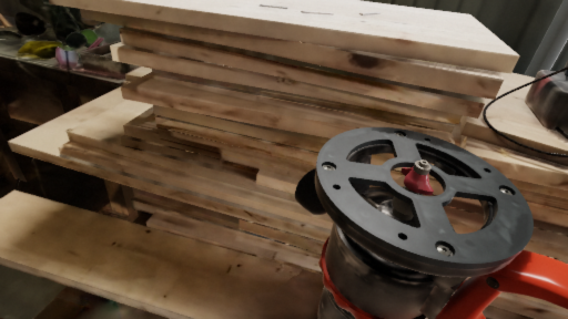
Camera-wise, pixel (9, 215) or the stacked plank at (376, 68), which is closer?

stacked plank at (376, 68)

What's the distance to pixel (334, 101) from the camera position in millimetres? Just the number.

418

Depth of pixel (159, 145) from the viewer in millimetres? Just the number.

541

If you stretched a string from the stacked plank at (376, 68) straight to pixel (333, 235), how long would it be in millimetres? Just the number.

176

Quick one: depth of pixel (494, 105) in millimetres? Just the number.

451

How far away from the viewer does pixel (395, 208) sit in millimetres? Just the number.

278

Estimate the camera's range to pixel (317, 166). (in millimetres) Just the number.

264

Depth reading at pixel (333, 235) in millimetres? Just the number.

302

